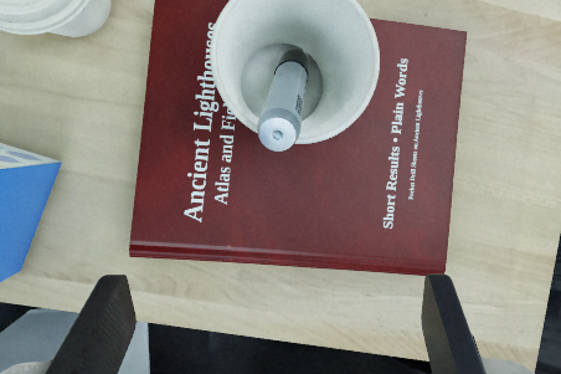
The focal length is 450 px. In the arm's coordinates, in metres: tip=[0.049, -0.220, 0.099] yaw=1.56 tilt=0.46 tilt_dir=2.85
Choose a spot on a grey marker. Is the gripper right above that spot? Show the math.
Grey marker: at (281, 133)
Spot straight below the gripper: (263, 196)
Gap right in the image ≈ 0.005 m
Gap up in the image ≈ 0.045 m
Image right, in the arm's axes = (cos(yaw), sin(yaw)) = (cos(1.56), sin(1.56)) = (0.011, 1.000)
Image up, in the arm's axes = (-sin(yaw), cos(yaw)) = (-1.000, 0.011)
Move = gap right × image right + gap up × image up = 0.005 × (0.011, 1.000) + 0.045 × (-1.000, 0.011) = (-0.045, 0.005) m
Goal = tip + move = (0.049, -0.220) + (-0.045, 0.005) = (0.004, -0.215) m
Length of the move = √((-0.045)² + 0.005²) = 0.045 m
Lined up (within 0.02 m)? 0.045 ≥ 0.02, so no
